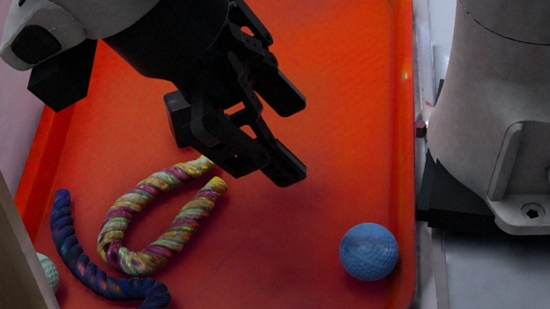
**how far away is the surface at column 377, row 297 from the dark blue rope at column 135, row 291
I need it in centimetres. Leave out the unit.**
16.8

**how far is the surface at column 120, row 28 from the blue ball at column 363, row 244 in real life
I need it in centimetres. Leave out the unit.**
22.9

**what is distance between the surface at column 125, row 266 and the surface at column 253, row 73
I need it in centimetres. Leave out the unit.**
16.5

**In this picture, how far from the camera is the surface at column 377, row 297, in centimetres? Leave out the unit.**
70.3

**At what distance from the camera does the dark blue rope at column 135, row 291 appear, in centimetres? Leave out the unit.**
70.4

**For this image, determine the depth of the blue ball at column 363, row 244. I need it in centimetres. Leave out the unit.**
68.6

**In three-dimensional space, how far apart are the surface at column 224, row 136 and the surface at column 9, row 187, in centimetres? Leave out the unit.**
24.9

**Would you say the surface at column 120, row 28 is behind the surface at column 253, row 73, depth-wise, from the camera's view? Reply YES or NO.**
NO

